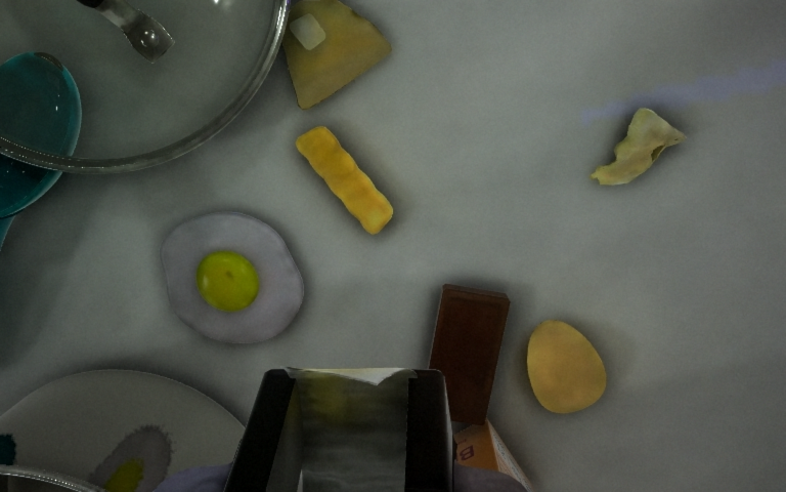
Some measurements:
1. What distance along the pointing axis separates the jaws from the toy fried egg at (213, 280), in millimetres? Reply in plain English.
The along-axis distance from the fingertips to the toy fried egg at (213, 280) works out to 152 millimetres.
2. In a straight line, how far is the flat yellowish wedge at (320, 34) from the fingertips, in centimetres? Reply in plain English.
From the fingertips, the distance to the flat yellowish wedge at (320, 34) comes to 18.5 centimetres.
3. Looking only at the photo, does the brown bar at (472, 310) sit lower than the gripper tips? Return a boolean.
False.
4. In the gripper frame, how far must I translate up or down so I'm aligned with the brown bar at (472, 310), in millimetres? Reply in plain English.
The gripper's vertical error to the brown bar at (472, 310), expressed in its own frame, is 52 millimetres down.
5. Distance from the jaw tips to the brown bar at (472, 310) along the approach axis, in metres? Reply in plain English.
The forward distance from the fingertips along the gripper's pointing direction to the brown bar at (472, 310) is 0.147 metres.
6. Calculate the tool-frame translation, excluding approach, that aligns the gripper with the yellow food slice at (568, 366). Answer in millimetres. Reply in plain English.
Aligning the claw with the yellow food slice at (568, 366) in the gripper's frame takes 93 millimetres to the right and 80 millimetres down.
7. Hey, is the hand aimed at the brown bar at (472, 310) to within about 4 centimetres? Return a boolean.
false
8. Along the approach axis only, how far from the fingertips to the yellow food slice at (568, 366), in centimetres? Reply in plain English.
Projected onto the approach axis, the distance from the fingertips to the yellow food slice at (568, 366) comes to 14.3 centimetres.
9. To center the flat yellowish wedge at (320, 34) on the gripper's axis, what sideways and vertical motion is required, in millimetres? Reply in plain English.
The sideways and vertical offset from the gripper's axis to the flat yellowish wedge at (320, 34) is 24 millimetres to the left and 71 millimetres up.
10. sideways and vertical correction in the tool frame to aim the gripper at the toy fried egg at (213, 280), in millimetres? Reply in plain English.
Aligning the claw with the toy fried egg at (213, 280) in the end effector's frame takes 78 millimetres to the left and 38 millimetres down.
